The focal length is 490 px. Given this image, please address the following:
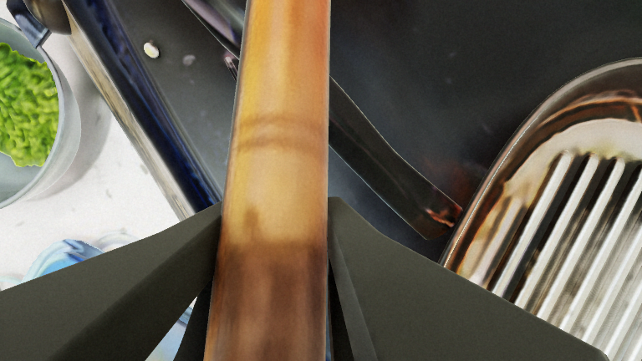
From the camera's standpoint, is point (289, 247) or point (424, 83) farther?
point (424, 83)

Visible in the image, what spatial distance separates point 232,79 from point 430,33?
0.137m

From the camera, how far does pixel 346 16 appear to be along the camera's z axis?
33.2 cm

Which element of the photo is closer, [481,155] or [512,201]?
[512,201]

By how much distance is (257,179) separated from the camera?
0.087 meters

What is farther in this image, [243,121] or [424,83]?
[424,83]

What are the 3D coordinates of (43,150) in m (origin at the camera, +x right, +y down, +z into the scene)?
(-0.245, -0.026, 0.433)

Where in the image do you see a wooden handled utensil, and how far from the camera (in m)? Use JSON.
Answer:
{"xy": [291, 220], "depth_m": 0.084}

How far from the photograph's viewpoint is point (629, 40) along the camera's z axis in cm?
32.7

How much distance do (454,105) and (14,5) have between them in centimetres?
34.0

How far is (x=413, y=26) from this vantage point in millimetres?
331

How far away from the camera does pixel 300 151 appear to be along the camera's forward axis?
90mm

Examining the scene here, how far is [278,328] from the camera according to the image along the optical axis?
76 mm

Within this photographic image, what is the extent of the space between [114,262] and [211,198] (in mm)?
274

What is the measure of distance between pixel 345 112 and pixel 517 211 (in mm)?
133

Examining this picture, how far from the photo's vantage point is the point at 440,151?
32.7 centimetres

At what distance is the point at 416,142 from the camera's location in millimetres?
328

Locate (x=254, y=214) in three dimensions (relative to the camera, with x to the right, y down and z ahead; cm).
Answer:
(-1.1, 0.6, 8.4)
